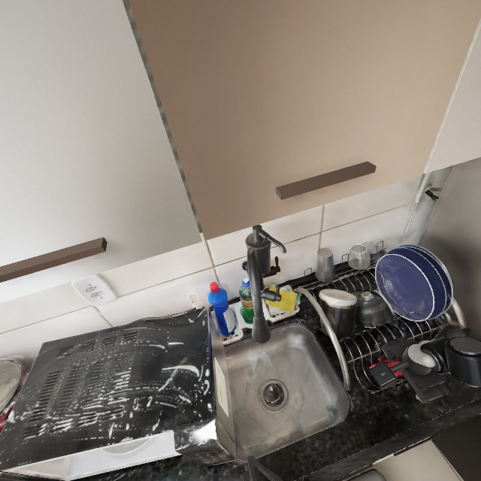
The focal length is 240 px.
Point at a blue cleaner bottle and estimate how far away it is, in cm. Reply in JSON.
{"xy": [222, 296], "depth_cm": 78.4}
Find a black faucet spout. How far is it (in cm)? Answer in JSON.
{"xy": [257, 331], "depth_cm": 57.2}
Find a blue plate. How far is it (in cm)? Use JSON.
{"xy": [409, 283], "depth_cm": 80.7}
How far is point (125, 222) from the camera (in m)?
0.317
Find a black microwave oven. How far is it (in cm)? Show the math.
Location: (146, 370)
Opposite edges: (103, 329), (118, 468)
Span in the image = sqrt((118 - 103)**2 + (468 - 329)**2) = 140 px
True span ~ 35.4 cm
Depth = focal length * true span / span in the image = 240 * 35.4 / 140 = 60.7 cm
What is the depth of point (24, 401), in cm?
56.9
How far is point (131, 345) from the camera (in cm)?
63.9
